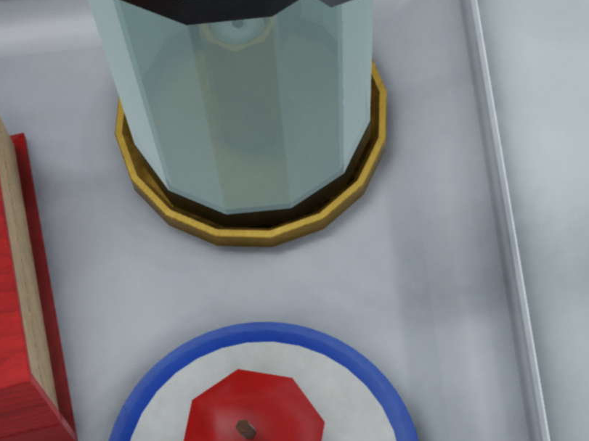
The range from the camera to the candlestick at pixel 134,168 is 18.6 inches.
The nearer to the camera, of pixel 242,437 and pixel 181,437, is pixel 242,437.
The camera is separated from pixel 314,439 by 15.0 inches.
The camera is separated from pixel 404,388 by 17.6 inches.
From where the picture was taken, pixel 98,133 is about 19.2 inches away.
The vector from pixel 314,439 to the candlestick at pixel 134,168 has a length of 5.3 inches.
The photo places pixel 137,177 at a depth of 18.5 inches.
Pixel 504,323 sits 17.6 inches from the camera.
